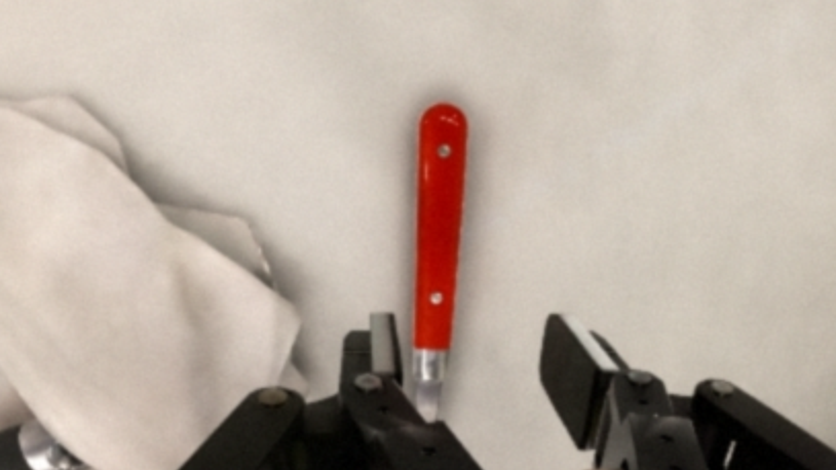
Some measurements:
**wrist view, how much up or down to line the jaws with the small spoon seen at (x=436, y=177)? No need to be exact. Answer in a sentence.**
In the eye-in-hand camera, the up/down gap between the gripper's aim and the small spoon seen at (x=436, y=177) is 0.04 m up.

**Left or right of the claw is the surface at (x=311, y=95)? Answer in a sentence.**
To bring the tool in line with the surface at (x=311, y=95), nudge it left.

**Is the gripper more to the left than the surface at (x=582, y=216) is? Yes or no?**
yes

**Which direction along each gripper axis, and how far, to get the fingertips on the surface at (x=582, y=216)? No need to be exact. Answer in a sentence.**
Using the gripper's own axes, the move from the fingertips to the surface at (x=582, y=216) is 0.05 m right, 0.02 m up and 0.06 m forward.

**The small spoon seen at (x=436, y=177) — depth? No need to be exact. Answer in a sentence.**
Relative to the camera, the small spoon seen at (x=436, y=177) sits at a depth of 0.20 m.

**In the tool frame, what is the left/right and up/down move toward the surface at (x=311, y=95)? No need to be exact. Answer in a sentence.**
To line the gripper up with the surface at (x=311, y=95) in its own frame, it should move 0.05 m left and 0.06 m up.

